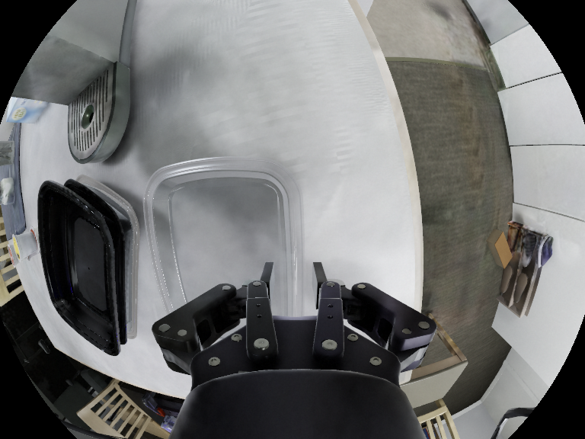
**Can you tell how far the cardboard box at (x=492, y=241) is from the camera?**
88.4 centimeters.

**From this vantage point, how far off is point (x=496, y=179)?**
85.6 centimeters.

**distance from camera to the chair at (x=115, y=381)?**
70.9 centimeters.

**How distant is the chair at (x=115, y=381) from the drip tray at (x=105, y=126)?**
155.7 centimeters.

**For this image, determine the depth of point (x=497, y=176).**
85.1 centimeters.

**Need to know if point (x=74, y=257) is further from the camera than point (x=305, y=389).**
Yes.

**Does the camera see point (x=196, y=124) from a shorter distance than point (x=238, y=411)?**
No.

